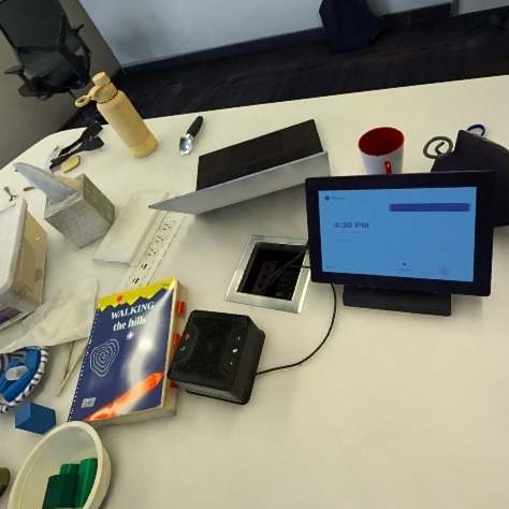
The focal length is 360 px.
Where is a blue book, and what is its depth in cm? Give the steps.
Pixel: (122, 372)
Endpoints: (121, 425), (134, 288)
Span in pixels = sqrt((134 - 121)^2 + (425 - 288)^2) = 138 px
Physical span: about 24.5 cm
Distance = focal length * physical span / span in pixels = 360 * 24.5 / 138 = 63.9 cm
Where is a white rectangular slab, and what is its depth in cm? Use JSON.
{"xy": [135, 224], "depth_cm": 91.7}
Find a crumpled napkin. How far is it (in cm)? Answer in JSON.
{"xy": [72, 308], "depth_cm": 79.6}
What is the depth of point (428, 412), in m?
0.480
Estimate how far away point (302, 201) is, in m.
0.804
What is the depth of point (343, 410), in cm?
51.4
